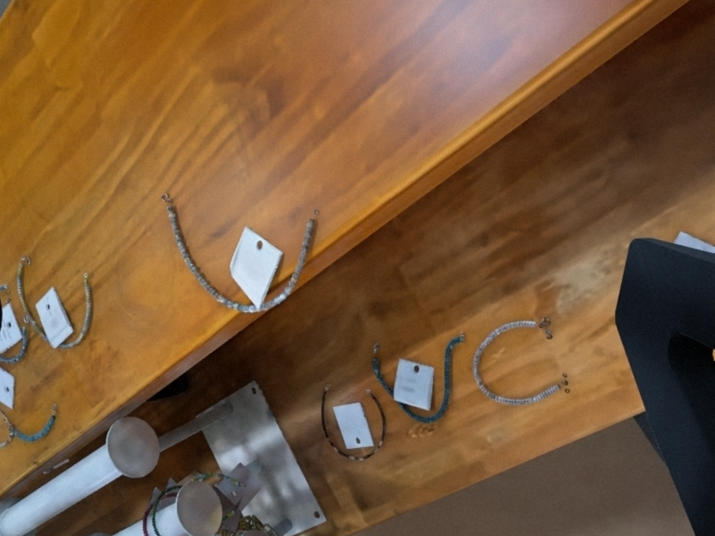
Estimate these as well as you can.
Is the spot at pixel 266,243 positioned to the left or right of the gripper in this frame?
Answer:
Should be left.
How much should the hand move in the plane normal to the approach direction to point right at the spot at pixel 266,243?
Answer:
Shift 0.011 meters to the left and 0.167 meters down.
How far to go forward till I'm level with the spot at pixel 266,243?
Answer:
I'd say 0.291 meters.
